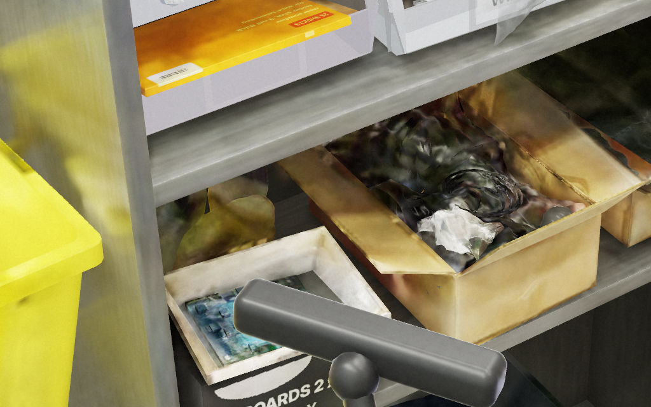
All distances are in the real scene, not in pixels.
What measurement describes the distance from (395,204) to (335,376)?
36.09 inches

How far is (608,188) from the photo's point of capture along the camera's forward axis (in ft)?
6.442

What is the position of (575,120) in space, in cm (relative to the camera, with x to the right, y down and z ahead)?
(30.2, -10.0, 205.5)

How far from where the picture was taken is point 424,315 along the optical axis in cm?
195.9

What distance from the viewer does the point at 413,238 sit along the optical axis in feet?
6.211

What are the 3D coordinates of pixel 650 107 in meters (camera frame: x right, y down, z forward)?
(0.398, -0.117, 2.083)

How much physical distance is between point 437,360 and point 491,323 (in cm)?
92.3

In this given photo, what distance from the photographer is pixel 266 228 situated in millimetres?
1911

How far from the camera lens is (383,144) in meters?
2.057

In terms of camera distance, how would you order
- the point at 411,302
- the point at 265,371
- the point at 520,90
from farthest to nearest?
the point at 520,90 > the point at 411,302 > the point at 265,371

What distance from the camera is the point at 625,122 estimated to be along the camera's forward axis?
205.6 cm

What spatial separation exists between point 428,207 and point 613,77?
35.2 cm

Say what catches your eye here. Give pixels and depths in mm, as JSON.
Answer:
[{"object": "crumpled white wad", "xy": [471, 239], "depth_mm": 1880}, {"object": "brown open cardboard box", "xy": [539, 280], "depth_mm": 1944}]

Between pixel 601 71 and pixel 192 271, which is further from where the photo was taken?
pixel 601 71

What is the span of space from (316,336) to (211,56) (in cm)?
59.7

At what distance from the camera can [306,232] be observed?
73.06 inches

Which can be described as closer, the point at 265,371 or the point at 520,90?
the point at 265,371

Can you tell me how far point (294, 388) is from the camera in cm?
180.9
